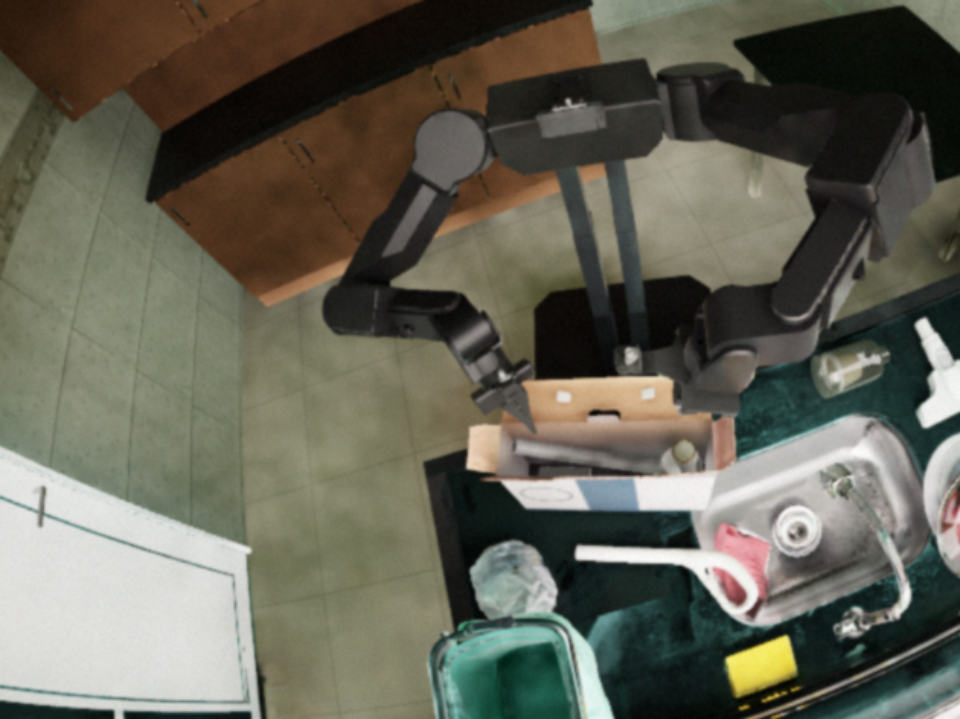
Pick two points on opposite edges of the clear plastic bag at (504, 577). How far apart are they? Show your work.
Actual size ≈ 13.1 cm
Opposite edges: (472, 581), (549, 573)
Size in the image = sqrt((549 - 472)^2 + (581 - 573)^2) = 77 px
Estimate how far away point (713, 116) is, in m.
0.720
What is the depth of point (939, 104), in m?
1.223
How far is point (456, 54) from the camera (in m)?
1.861
